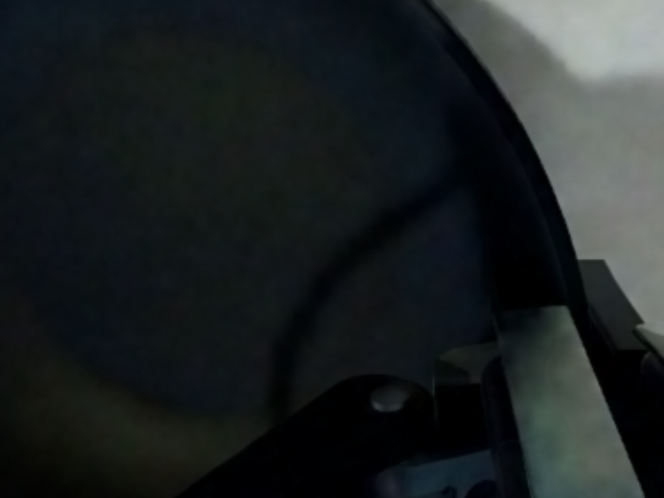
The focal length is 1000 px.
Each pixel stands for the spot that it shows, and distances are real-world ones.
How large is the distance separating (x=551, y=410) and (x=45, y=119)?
15.0 cm

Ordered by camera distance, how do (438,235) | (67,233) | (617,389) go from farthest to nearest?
(67,233)
(438,235)
(617,389)

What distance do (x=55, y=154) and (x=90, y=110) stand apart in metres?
0.01

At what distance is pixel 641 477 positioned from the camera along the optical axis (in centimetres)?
13.0

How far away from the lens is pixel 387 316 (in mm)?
215

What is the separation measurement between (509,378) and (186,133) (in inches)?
4.72

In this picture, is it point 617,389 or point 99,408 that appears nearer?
point 617,389

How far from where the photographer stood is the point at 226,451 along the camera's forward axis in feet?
0.77

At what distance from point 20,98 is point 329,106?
6.7cm

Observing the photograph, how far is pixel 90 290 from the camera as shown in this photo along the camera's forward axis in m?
0.23

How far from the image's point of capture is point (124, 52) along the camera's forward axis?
0.21 meters

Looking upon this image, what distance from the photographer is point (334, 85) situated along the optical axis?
7.83 inches

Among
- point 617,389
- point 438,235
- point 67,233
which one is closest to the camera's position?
point 617,389

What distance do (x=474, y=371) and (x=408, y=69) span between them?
0.224 feet

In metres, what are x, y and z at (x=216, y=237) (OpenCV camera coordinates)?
(-0.025, -0.003, 0.219)

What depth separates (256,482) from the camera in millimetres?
106

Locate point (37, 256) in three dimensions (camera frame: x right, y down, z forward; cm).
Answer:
(-6.6, 0.2, 23.1)

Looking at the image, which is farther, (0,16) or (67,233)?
(67,233)

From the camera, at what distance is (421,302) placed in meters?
0.21

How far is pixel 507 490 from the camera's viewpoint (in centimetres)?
9.7

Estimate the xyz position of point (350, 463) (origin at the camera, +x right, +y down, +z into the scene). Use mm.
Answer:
(2, 23, 111)

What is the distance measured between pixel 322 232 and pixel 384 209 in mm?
15
